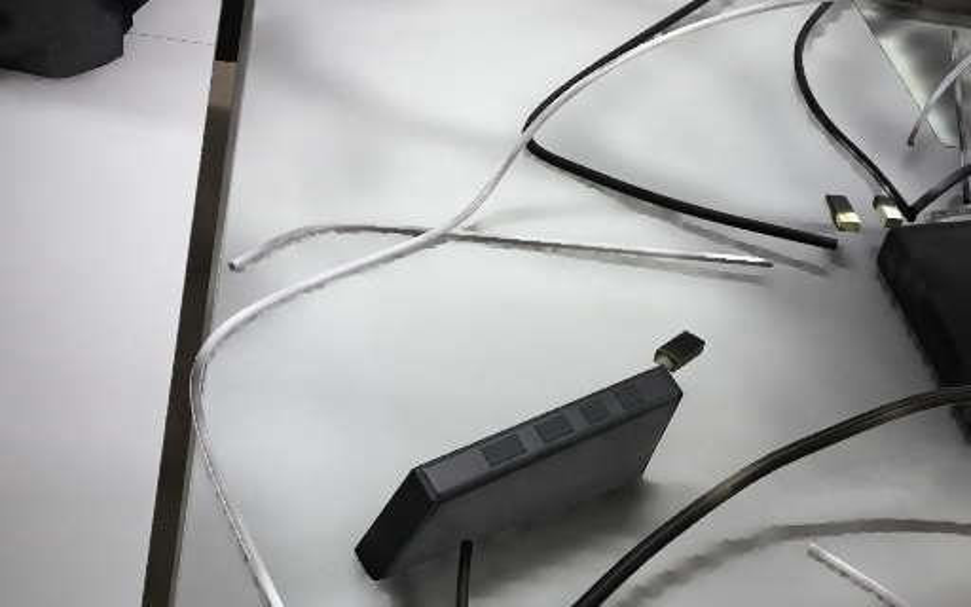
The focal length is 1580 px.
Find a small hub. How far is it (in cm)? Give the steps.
Position in the image: (632, 420)
Endpoints: (360, 541), (677, 409)
Apparent span = √((677 − 360)² + (541 − 409)²) = 343 px
Real span ≈ 10.8 cm
Depth = focal length × real span / apparent span = 1580 × 10.8 / 343 = 49.7 cm
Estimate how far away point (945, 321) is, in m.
0.60
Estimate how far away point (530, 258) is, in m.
0.62
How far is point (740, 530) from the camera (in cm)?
51.2
